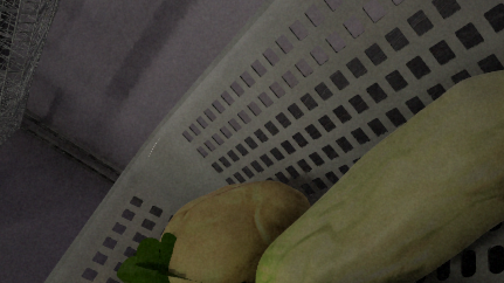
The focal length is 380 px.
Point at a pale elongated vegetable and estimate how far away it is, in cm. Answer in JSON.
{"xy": [397, 241], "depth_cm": 12.4}
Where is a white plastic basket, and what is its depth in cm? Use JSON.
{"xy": [181, 166], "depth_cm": 26.3}
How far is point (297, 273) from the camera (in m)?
0.142
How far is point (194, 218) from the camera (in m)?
0.188
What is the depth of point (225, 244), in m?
0.172
